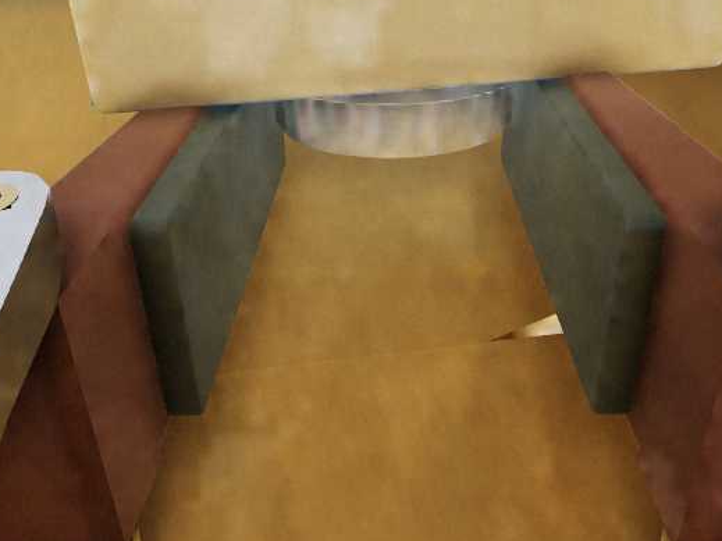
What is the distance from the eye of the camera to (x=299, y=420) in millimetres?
83

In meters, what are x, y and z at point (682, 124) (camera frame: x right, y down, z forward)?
(0.051, -0.023, 0.111)

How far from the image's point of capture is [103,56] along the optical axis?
70mm

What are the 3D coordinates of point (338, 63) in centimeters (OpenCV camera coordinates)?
(-0.2, -2.2, 7.5)

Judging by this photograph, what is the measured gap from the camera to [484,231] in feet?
0.37

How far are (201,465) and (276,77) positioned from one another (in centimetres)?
4.2

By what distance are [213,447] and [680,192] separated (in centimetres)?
5.4

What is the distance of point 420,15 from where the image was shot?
0.07 meters

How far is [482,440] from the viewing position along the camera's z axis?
8.2cm

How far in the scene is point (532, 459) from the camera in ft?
0.26

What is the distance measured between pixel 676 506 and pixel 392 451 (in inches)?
1.36

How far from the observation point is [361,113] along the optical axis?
0.09 meters

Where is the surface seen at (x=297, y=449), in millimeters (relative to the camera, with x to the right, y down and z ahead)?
(-7, 20, 80)

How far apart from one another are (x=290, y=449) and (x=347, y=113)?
0.04 m

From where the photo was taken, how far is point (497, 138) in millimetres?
135

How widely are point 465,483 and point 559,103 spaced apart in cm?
4.2

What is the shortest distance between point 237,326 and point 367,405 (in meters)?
0.02

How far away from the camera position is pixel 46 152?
0.12 metres
